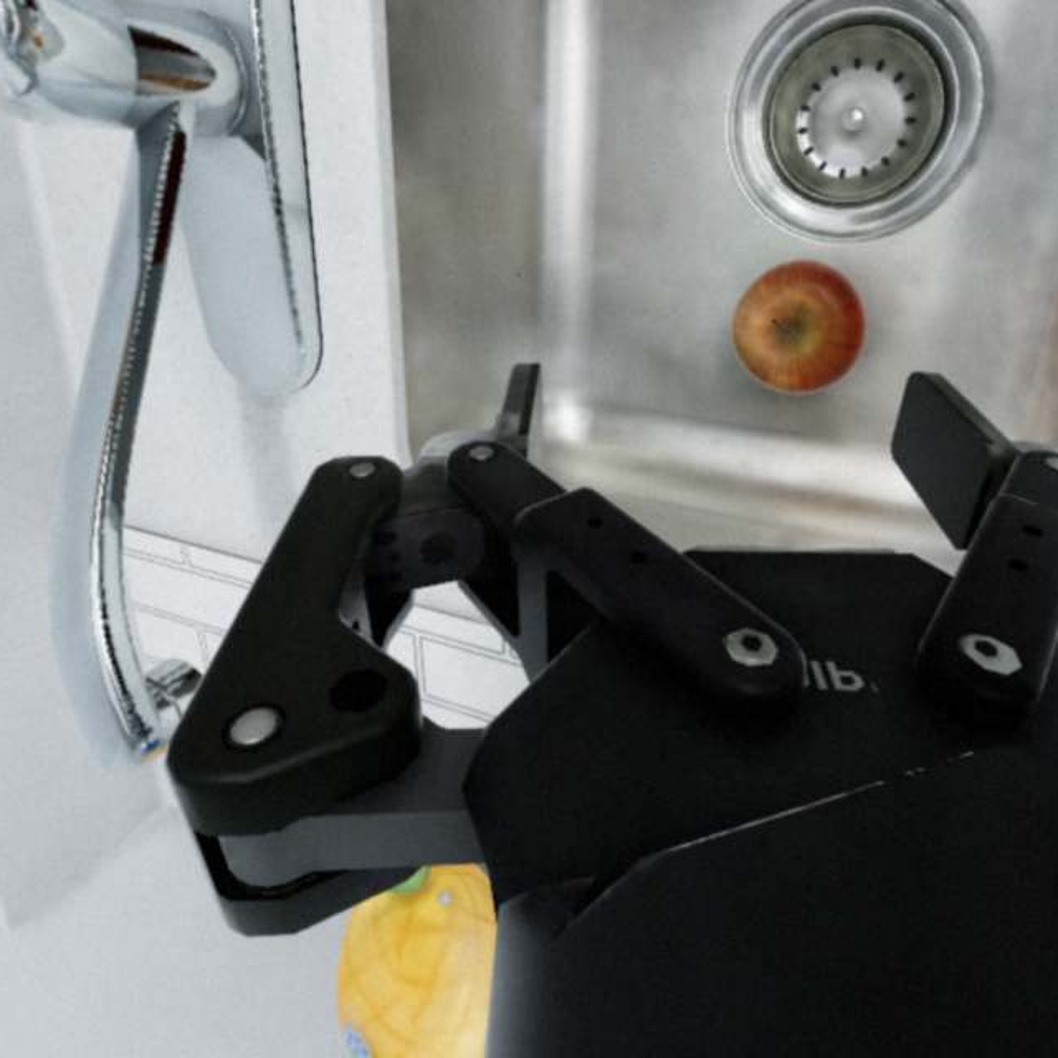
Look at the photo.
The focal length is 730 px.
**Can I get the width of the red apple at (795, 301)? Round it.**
In reality, the red apple at (795, 301) is 0.06 meters wide.

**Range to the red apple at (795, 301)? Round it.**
The camera depth at the red apple at (795, 301) is 0.33 meters.

